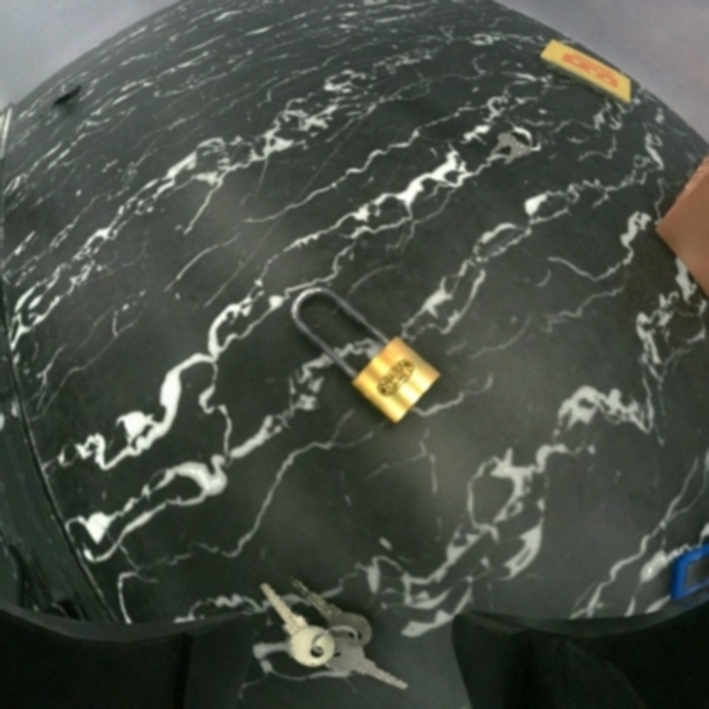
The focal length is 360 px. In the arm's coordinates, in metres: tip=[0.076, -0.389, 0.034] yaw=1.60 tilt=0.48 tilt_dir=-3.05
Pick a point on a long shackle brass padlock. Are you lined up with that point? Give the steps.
Long shackle brass padlock: pixel (398, 369)
Where the gripper would land: (359, 561)
Offset right in the picture ≈ 0.016 m
Offset up in the picture ≈ 0.083 m
Picture right, in the arm's axes = (cos(yaw), sin(yaw)) = (cos(1.60), sin(1.60)) = (-0.029, 1.000)
Picture up, in the arm's axes = (-sin(yaw), cos(yaw)) = (-1.000, -0.029)
Move = offset right * picture right + offset up * picture up = 0.016 * (-0.029, 1.000) + 0.083 * (-1.000, -0.029) = (-0.083, 0.014) m
New position = tip + move = (0.076, -0.389) + (-0.083, 0.014) = (-0.007, -0.375) m
Length of the move = sqrt((-0.083)^2 + 0.014^2) = 0.084 m
Lined up (within 0.02 m)? 0.084 >= 0.02, so no
